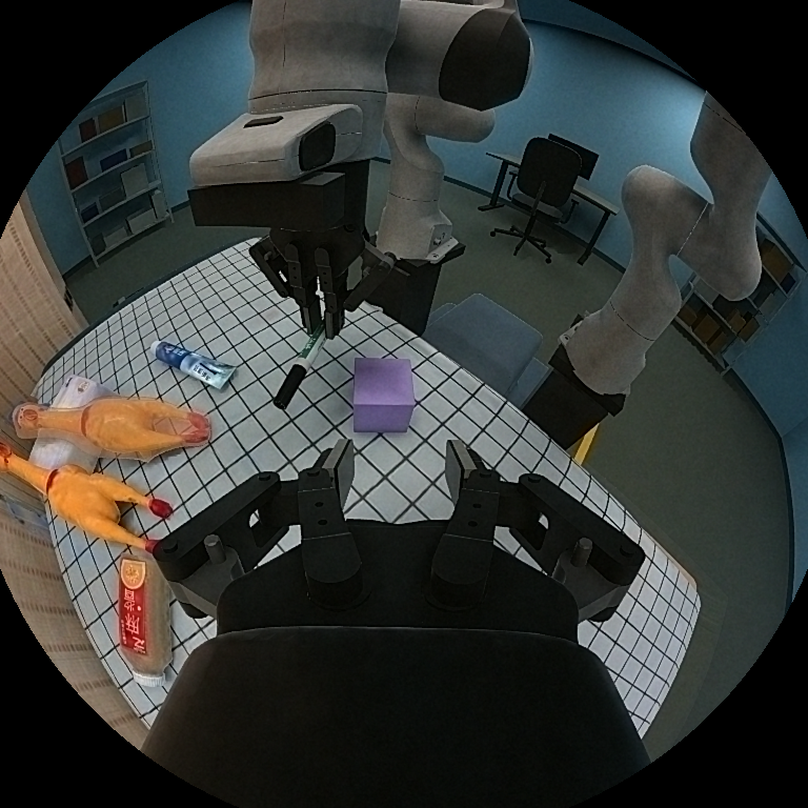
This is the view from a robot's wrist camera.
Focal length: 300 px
will need to grip the purple cube at (389, 390), how wide is it
Report lengths in mm. Number only.
70
What depth would a depth sensor at the camera report for the orange rubber chicken at (88, 504)? Report lengths in mm. Number only.
198
Identify the one closer to the camera: the pen at (305, 358) or the purple cube at (389, 390).
pen
